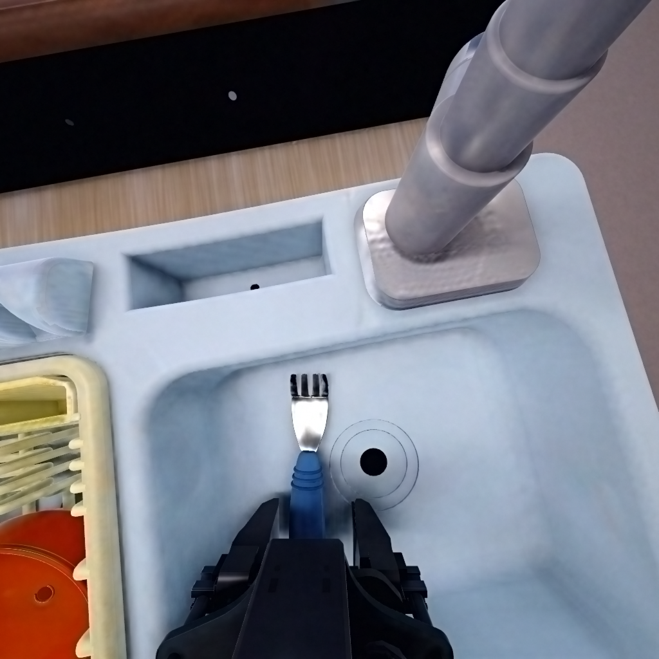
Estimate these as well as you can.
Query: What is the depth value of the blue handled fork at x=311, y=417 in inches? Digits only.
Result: 6.0
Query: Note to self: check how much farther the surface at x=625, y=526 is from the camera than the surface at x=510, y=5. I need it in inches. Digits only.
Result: 2.6
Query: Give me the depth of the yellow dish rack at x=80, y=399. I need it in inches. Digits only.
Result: 3.6
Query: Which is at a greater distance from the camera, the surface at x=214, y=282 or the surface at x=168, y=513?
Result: surface at x=214, y=282
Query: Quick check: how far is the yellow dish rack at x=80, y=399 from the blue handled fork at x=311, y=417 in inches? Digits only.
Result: 4.5
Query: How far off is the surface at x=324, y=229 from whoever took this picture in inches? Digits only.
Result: 4.2
